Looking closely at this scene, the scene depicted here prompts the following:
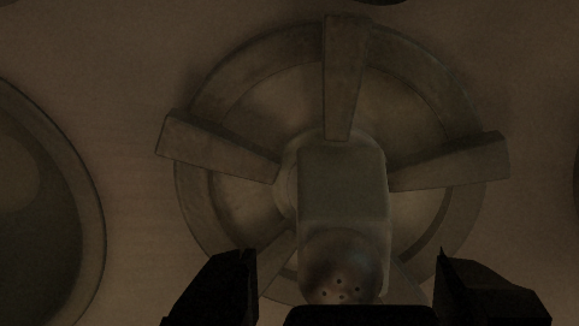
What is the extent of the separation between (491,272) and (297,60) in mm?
110

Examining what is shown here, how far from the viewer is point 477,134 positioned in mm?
227

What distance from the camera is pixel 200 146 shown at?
0.22 metres

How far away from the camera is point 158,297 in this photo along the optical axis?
0.28 m

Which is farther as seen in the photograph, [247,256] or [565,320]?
[565,320]

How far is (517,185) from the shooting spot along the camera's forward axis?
24.4 centimetres

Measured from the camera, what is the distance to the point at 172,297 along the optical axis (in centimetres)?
27.5

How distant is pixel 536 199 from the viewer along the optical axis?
0.25m

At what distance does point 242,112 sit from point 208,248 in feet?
0.21

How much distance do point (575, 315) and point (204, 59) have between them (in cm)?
20.9

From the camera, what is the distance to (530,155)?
0.24 meters

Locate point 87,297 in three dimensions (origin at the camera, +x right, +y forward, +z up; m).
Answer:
(-0.095, 0.274, -0.063)

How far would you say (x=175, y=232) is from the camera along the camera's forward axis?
262mm

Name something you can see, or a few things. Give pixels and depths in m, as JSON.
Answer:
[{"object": "container", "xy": [347, 196], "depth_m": 0.189}]

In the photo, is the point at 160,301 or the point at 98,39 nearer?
the point at 98,39

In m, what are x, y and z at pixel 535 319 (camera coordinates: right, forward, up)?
(0.053, 0.122, -0.034)

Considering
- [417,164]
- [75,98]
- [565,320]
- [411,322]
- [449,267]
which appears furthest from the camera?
[565,320]

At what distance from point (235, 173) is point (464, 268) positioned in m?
0.10
